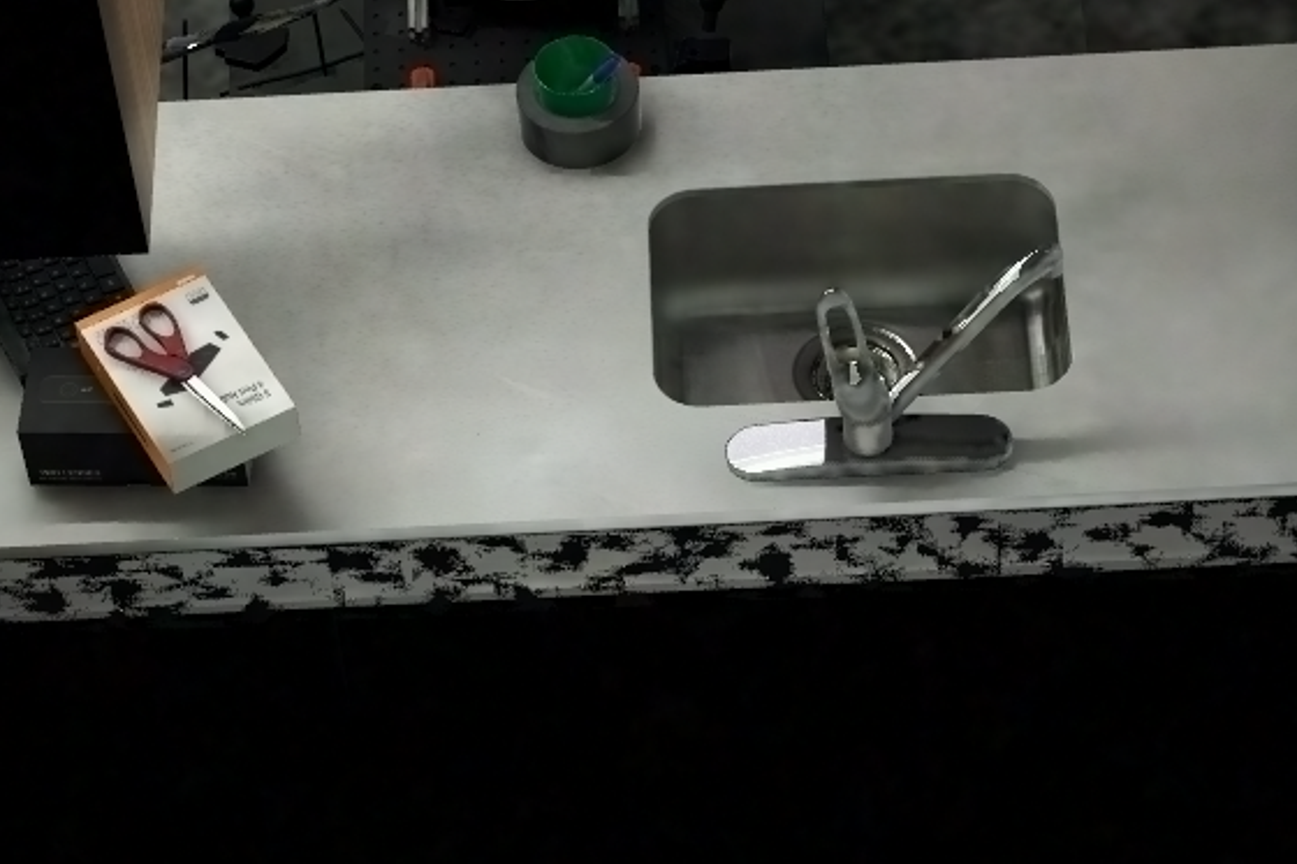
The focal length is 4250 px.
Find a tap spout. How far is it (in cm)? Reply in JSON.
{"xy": [1034, 265], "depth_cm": 373.0}
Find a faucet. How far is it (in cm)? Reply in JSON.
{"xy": [793, 445], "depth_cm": 379.0}
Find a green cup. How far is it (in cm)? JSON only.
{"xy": [561, 61], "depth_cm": 404.6}
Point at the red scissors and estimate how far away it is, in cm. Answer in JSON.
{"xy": [184, 371], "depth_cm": 374.2}
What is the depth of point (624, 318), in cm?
391.6
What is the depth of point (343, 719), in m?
4.103
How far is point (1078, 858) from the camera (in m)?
4.371
